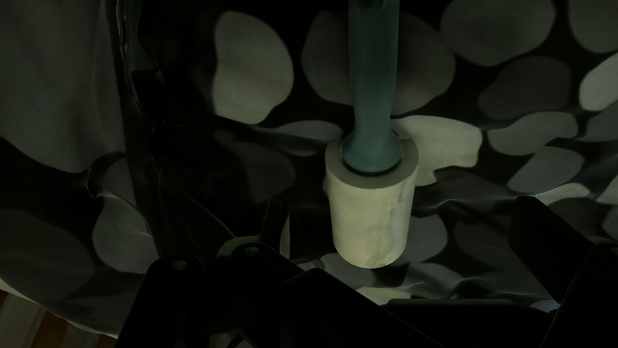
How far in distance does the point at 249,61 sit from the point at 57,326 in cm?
57.7

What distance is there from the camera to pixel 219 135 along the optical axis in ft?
0.886

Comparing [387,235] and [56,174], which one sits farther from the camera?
[387,235]

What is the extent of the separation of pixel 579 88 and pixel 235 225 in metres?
0.264

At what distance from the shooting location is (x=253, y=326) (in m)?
0.116

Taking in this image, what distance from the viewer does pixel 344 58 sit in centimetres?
23.8

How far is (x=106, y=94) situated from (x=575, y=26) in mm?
234

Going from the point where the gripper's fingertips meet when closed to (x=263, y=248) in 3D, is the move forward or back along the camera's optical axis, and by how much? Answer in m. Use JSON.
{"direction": "back", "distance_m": 0.057}

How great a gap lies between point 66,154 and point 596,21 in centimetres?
28.6

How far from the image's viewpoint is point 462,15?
0.702 ft

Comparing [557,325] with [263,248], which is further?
[263,248]

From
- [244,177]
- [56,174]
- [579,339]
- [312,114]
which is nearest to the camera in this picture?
[579,339]

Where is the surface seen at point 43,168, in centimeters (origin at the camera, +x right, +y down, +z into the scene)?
(-13.7, -0.3, 21.2)

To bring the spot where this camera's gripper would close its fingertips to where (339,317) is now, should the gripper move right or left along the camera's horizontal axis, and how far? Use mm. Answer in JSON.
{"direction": "left", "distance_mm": 29}

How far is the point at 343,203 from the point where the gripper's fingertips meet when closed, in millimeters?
109

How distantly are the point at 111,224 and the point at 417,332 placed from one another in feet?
0.737

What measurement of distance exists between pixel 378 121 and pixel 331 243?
6.46 inches

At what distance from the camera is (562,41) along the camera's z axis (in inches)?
8.62

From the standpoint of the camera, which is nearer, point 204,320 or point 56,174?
point 204,320

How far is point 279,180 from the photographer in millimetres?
321

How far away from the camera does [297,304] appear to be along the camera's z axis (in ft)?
0.291

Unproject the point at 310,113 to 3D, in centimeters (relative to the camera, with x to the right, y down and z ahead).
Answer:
(0.1, -4.0, 27.0)

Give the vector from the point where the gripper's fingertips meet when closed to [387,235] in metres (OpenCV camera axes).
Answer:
(0.022, 0.032, 0.126)

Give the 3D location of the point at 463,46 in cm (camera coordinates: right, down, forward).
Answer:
(8.3, -6.9, 22.2)

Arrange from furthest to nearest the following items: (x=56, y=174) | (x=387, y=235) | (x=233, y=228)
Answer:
(x=233, y=228)
(x=387, y=235)
(x=56, y=174)

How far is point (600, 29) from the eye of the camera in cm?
21.8

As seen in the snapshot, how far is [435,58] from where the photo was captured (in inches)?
8.81
